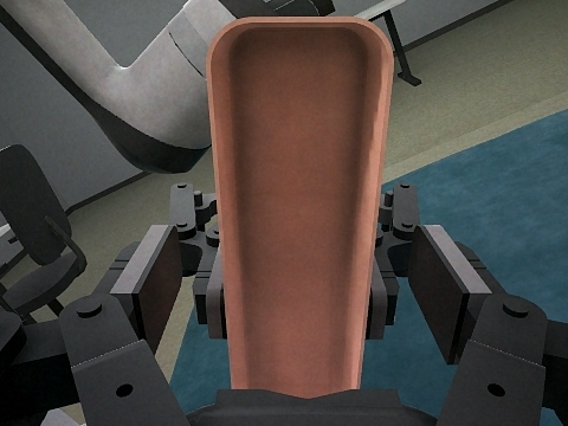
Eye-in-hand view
> Does reaching the surface at column 540, row 290 mean moving the hand left or right? Reply in plain English.
Right, that's it.
> Give the distance from the end effector fingertips to the toothbrush case at column 273, row 123. Reply in plain English.
About 40mm straight-line.
> From the tips of the fingers, how far forward along the approach axis is the surface at column 540, row 290? Reply in plain English.
About 204mm, forward only.
> The surface at column 211, row 202 is on the left or the right of the end effector? Reply in plain English.
Pretty sure it's left.
